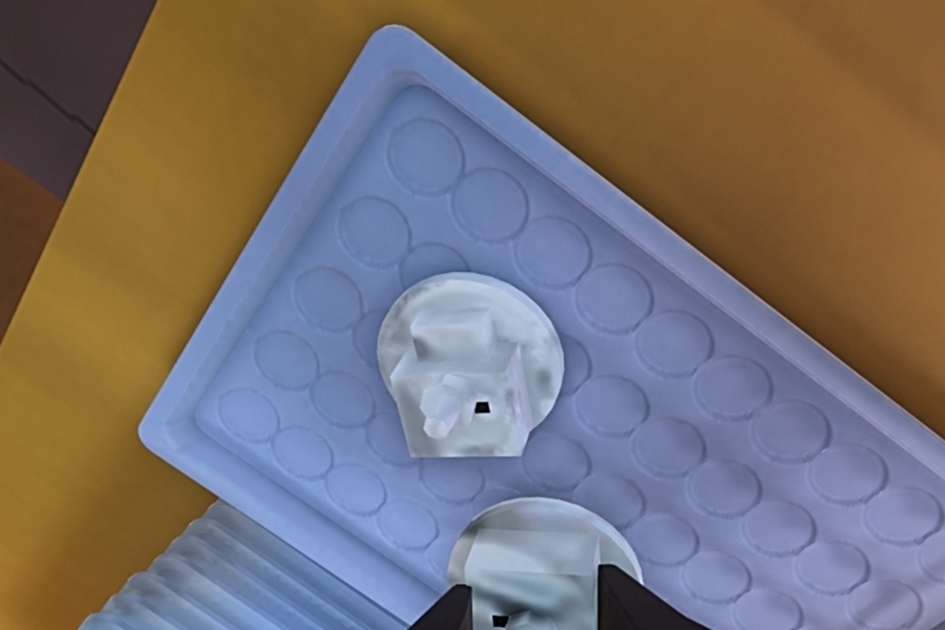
Q: Hey, how wide's the white disc assembly seen at 488,393?
A: 33 mm
